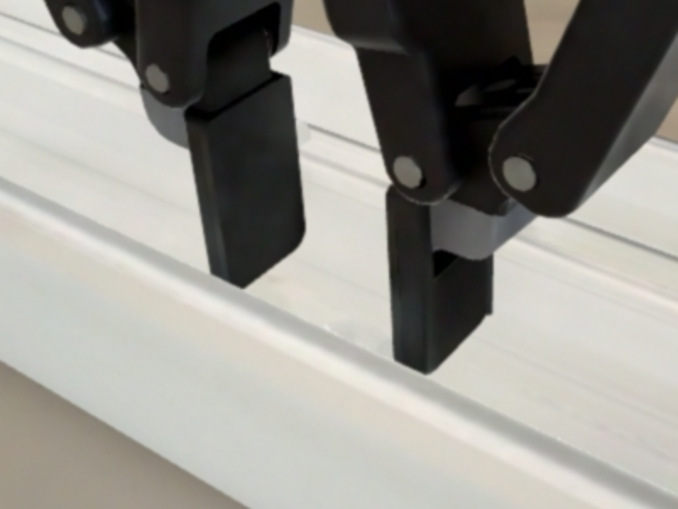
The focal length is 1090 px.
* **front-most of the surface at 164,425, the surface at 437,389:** The surface at 437,389
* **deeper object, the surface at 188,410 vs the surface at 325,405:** The surface at 188,410
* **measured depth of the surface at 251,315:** 7.2 in
